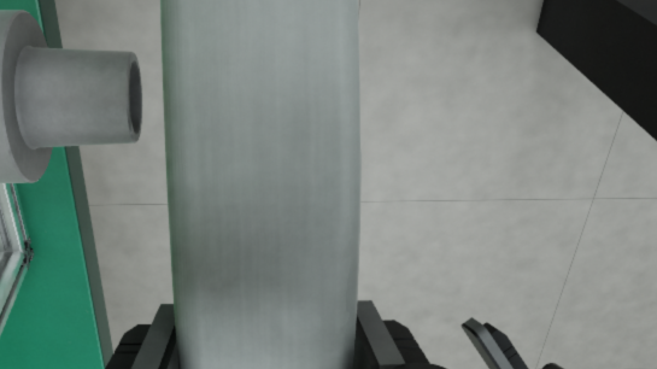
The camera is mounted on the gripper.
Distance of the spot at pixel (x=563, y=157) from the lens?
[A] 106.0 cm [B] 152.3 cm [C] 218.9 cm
B
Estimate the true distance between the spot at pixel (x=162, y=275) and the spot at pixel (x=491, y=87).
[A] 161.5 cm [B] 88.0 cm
B
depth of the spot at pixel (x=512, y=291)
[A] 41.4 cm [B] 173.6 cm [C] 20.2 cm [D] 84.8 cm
B
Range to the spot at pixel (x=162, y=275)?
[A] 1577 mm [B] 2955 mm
A
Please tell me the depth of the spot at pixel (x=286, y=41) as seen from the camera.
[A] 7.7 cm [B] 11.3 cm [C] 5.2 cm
B
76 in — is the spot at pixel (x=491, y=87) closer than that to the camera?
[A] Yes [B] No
A
